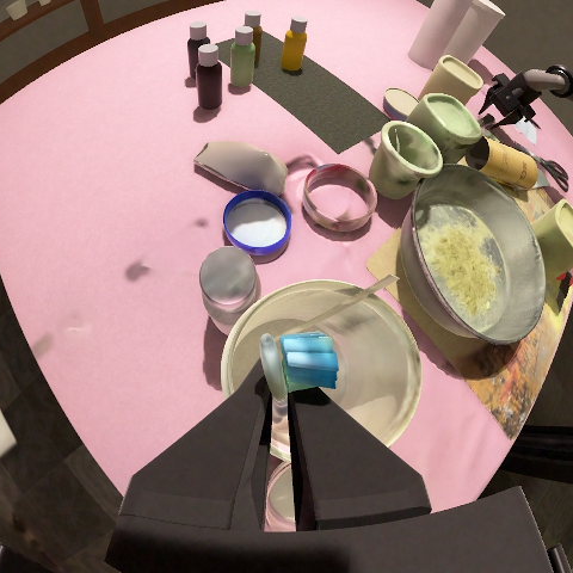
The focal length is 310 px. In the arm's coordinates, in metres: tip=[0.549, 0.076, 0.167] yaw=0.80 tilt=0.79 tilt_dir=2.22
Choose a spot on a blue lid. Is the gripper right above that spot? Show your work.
Blue lid: at (266, 226)
Spot straight below the gripper: (253, 370)
Gap right in the picture ~ 0.013 m
Gap up in the picture ~ 0.152 m
Picture right, in the arm's axes = (cos(yaw), sin(yaw)) = (cos(0.80), sin(0.80)) = (0.697, 0.717)
Picture up, in the arm's axes = (-sin(yaw), cos(yaw)) = (-0.717, 0.697)
Move = gap right * picture right + gap up * picture up = 0.013 * (0.697, 0.717) + 0.152 * (-0.717, 0.697) = (-0.100, 0.115) m
New position = tip + move = (0.549, 0.076) + (-0.100, 0.115) = (0.449, 0.191) m
Length of the move = sqrt((-0.100)**2 + 0.115**2) = 0.152 m
Lined up (within 0.02 m)? 0.152 >= 0.02, so no
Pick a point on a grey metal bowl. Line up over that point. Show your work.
Grey metal bowl: at (460, 191)
Spot straight below the gripper: (253, 370)
Gap right in the picture ~ 0.280 m
Gap up in the picture ~ 0.221 m
Picture right, in the arm's axes = (cos(yaw), sin(yaw)) = (cos(0.80), sin(0.80)) = (0.697, 0.717)
Picture up, in the arm's axes = (-sin(yaw), cos(yaw)) = (-0.717, 0.697)
Move = gap right * picture right + gap up * picture up = 0.280 * (0.697, 0.717) + 0.221 * (-0.717, 0.697) = (0.037, 0.355) m
New position = tip + move = (0.549, 0.076) + (0.037, 0.355) = (0.586, 0.431) m
Length of the move = sqrt(0.037**2 + 0.355**2) = 0.357 m
Already lined up (within 0.02 m)? 0.357 >= 0.02, so no
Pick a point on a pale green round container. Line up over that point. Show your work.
Pale green round container: at (390, 170)
Spot straight below the gripper: (253, 370)
Gap right in the picture ~ 0.151 m
Gap up in the picture ~ 0.211 m
Picture right, in the arm's axes = (cos(yaw), sin(yaw)) = (cos(0.80), sin(0.80)) = (0.697, 0.717)
Picture up, in the arm's axes = (-sin(yaw), cos(yaw)) = (-0.717, 0.697)
Move = gap right * picture right + gap up * picture up = 0.151 * (0.697, 0.717) + 0.211 * (-0.717, 0.697) = (-0.046, 0.255) m
New position = tip + move = (0.549, 0.076) + (-0.046, 0.255) = (0.503, 0.331) m
Length of the move = sqrt((-0.046)**2 + 0.255**2) = 0.259 m
Already lined up (within 0.02 m)? 0.259 >= 0.02, so no
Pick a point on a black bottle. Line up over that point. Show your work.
Black bottle: at (210, 85)
Spot straight below the gripper: (253, 370)
Gap right in the picture ~ -0.063 m
Gap up in the picture ~ 0.339 m
Picture right, in the arm's axes = (cos(yaw), sin(yaw)) = (cos(0.80), sin(0.80)) = (0.697, 0.717)
Picture up, in the arm's axes = (-sin(yaw), cos(yaw)) = (-0.717, 0.697)
Move = gap right * picture right + gap up * picture up = -0.063 * (0.697, 0.717) + 0.339 * (-0.717, 0.697) = (-0.287, 0.191) m
New position = tip + move = (0.549, 0.076) + (-0.287, 0.191) = (0.262, 0.267) m
Length of the move = sqrt((-0.287)**2 + 0.191**2) = 0.345 m
Already lined up (within 0.02 m)? 0.345 >= 0.02, so no
